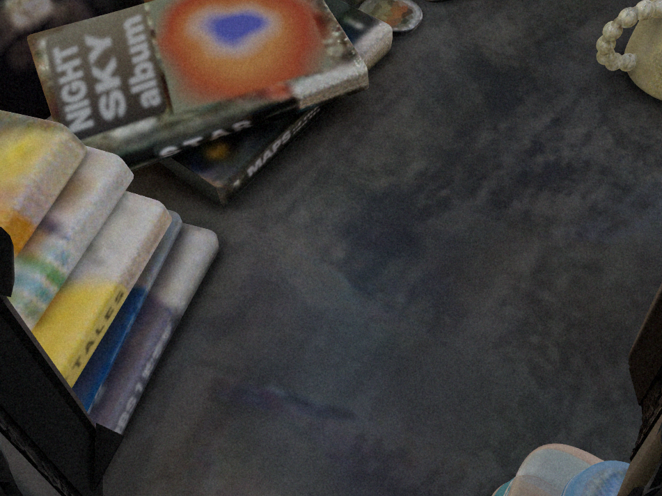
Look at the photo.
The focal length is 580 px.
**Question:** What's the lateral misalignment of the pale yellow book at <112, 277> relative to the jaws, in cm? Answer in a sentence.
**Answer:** The sideways correction needed to align the end effector with the pale yellow book at <112, 277> is 13.6cm left.

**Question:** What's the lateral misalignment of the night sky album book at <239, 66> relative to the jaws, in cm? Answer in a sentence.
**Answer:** The sideways correction needed to align the end effector with the night sky album book at <239, 66> is 7.3cm left.

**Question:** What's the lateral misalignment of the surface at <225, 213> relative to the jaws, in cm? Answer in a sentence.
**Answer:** The sideways correction needed to align the end effector with the surface at <225, 213> is 8.7cm left.

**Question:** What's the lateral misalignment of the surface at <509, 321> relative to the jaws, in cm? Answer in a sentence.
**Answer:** The sideways correction needed to align the end effector with the surface at <509, 321> is 11.2cm right.

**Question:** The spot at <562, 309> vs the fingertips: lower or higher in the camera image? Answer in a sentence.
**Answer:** In the camera image, the spot at <562, 309> appears lower than the fingertips.

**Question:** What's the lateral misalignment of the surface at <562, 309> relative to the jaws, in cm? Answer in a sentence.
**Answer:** The sideways correction needed to align the end effector with the surface at <562, 309> is 15.0cm right.

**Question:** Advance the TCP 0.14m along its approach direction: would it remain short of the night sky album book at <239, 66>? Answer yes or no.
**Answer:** Yes.

